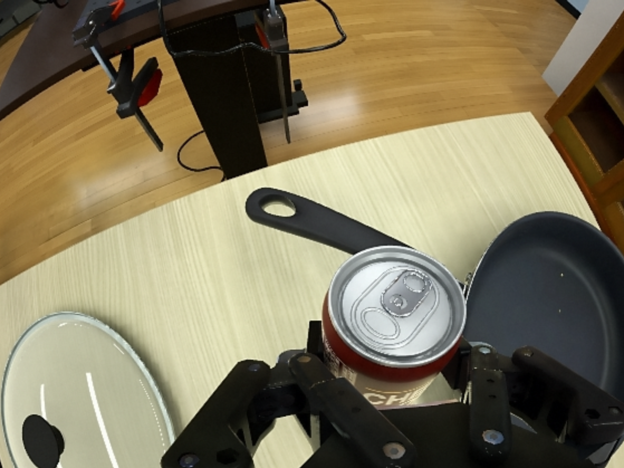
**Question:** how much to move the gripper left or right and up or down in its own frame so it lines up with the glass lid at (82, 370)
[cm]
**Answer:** It's 26.7 cm to the left and 8.2 cm down in the gripper's frame.

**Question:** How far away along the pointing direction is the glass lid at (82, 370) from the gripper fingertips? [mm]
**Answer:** Estimated 67 mm.

